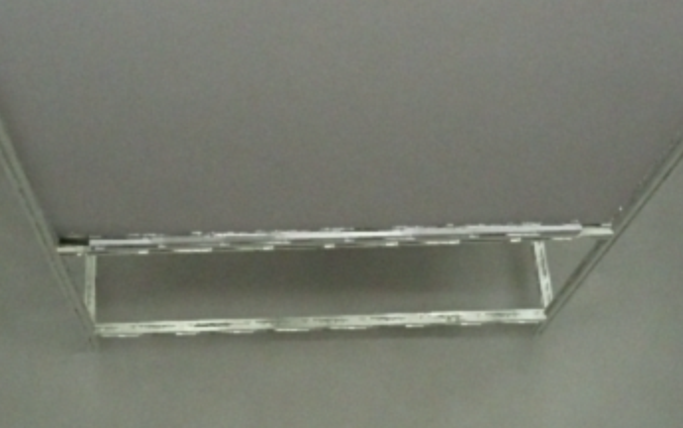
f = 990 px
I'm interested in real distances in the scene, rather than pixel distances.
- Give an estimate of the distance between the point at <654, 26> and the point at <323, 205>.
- 2.5 feet.
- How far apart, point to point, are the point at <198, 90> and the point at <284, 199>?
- 1.4 feet.
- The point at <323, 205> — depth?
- 6.7 feet.
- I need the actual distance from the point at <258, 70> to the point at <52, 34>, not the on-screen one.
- 1.1 feet.
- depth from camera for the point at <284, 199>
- 6.6 feet.
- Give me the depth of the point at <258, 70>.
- 5.3 feet.
